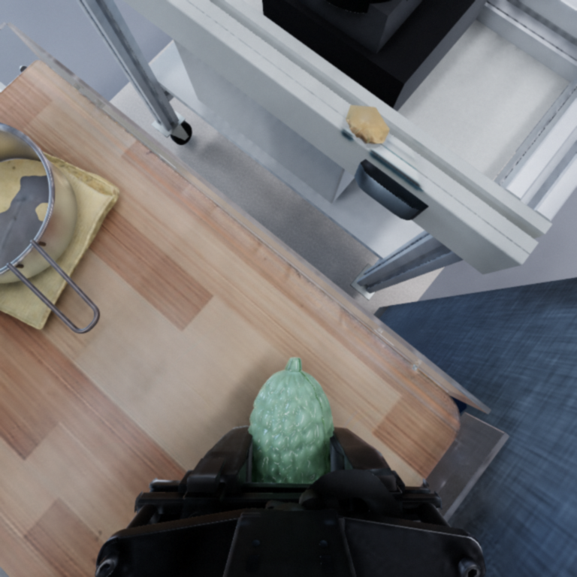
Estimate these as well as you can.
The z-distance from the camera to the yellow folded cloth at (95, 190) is 0.180 m.
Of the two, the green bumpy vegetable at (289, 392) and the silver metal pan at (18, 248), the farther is the silver metal pan.
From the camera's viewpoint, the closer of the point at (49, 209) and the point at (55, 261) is the point at (49, 209).
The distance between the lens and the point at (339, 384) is 0.170 m.
